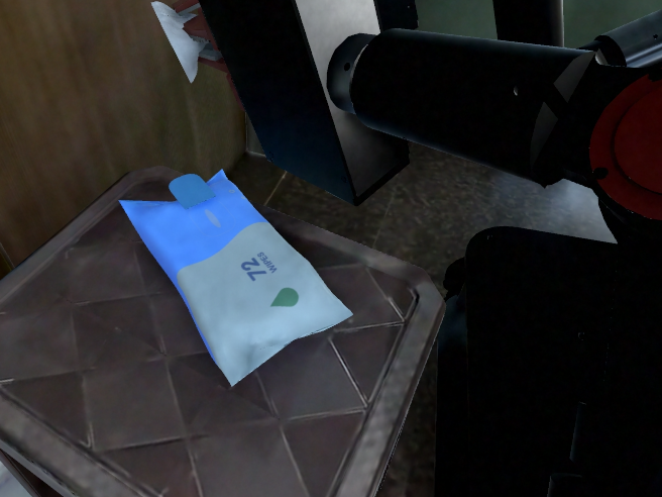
Prompt: Which is the far one, the point at (612, 443) or the white wet wipe at (183, 47)?
Response: I'd go with the white wet wipe at (183, 47).

Prompt: Which is the far one, the point at (203, 413) or the point at (225, 21)?
Response: I'd go with the point at (203, 413).

Prompt: Which is the far one, the point at (481, 353) or the point at (94, 173)?
Response: I'd go with the point at (94, 173).

Prompt: Which is the far one, the point at (517, 444) or the point at (204, 119)?
Response: I'd go with the point at (204, 119).

